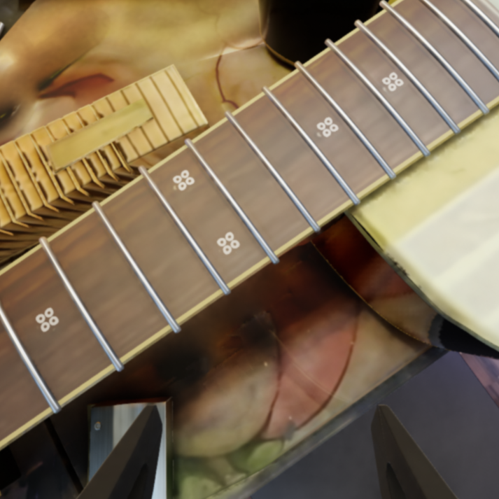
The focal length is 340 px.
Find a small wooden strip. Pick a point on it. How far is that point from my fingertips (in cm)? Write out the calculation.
Where the fingertips would meet: at (266, 414), depth ~ 11.2 cm
Small wooden strip: at (117, 122), depth ~ 20.2 cm
Ahead = object depth - fingertip depth = 20.2 - 11.2 = 9.0 cm
Right of the fingertips ~ -8.8 cm
Down from the fingertips ~ -12.7 cm
Distance = sqrt(ahead**2 + right**2 + down**2) = sqrt(9.0**2 + (-8.8)**2 + (-12.7)**2) = 17.9 cm
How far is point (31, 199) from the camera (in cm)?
19.5
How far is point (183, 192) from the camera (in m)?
0.120
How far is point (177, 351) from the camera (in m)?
0.217
